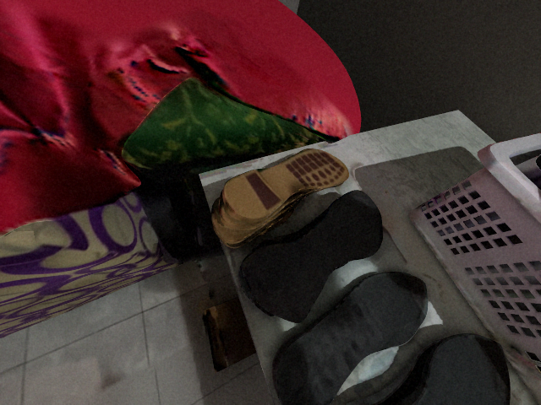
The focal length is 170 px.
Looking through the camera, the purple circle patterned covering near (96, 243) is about 264 mm away.
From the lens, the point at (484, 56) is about 472 mm away.
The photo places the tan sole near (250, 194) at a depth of 195 mm.
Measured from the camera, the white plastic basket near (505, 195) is 199 mm away.
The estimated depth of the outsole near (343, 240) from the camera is 224 mm.
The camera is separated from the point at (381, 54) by 690 mm.
